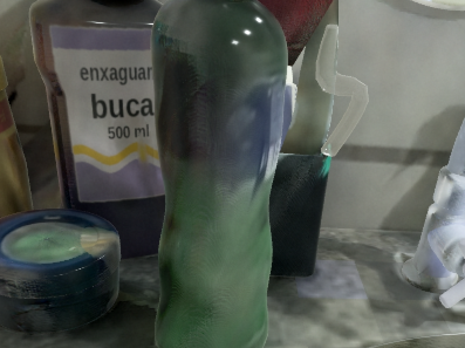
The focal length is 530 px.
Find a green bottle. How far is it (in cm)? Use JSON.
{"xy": [202, 109], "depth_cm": 21.4}
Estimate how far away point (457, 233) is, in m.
0.350
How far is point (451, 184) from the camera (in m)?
0.347
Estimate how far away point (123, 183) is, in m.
0.344
